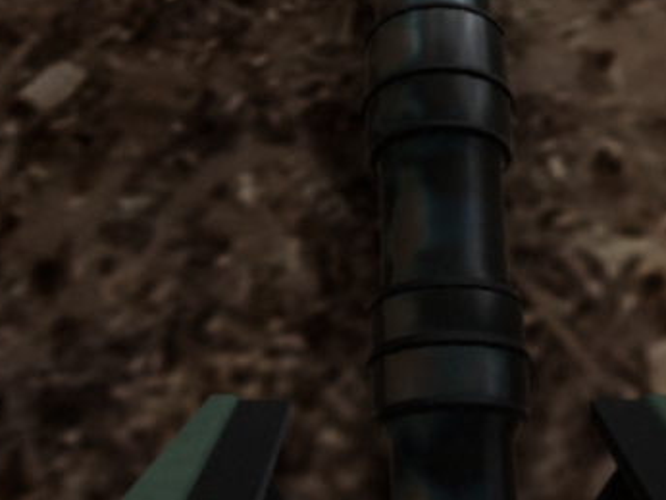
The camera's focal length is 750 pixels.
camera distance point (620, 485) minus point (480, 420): -37 mm
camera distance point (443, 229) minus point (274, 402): 49 mm
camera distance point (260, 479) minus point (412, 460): -54 mm
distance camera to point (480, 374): 145 mm
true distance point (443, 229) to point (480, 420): 41 mm
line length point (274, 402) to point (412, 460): 44 mm
